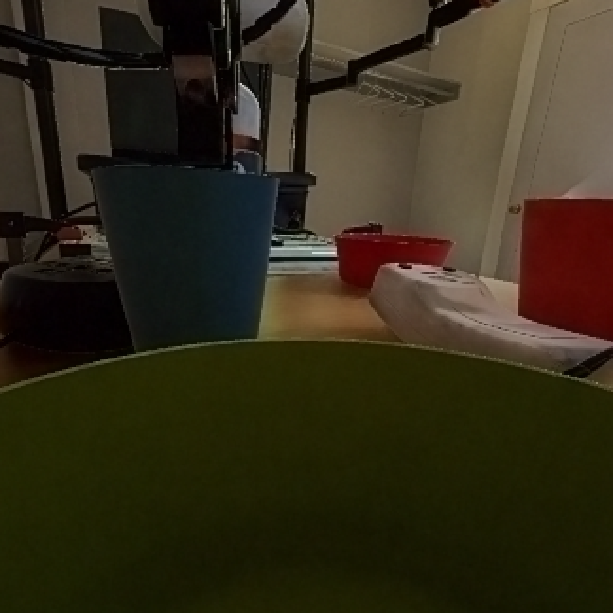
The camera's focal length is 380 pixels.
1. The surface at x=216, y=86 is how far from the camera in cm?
17 centimeters
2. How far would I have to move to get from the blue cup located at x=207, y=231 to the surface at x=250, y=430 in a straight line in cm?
8 centimeters
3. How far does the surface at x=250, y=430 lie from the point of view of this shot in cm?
7 centimeters
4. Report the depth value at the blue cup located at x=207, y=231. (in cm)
13 centimeters
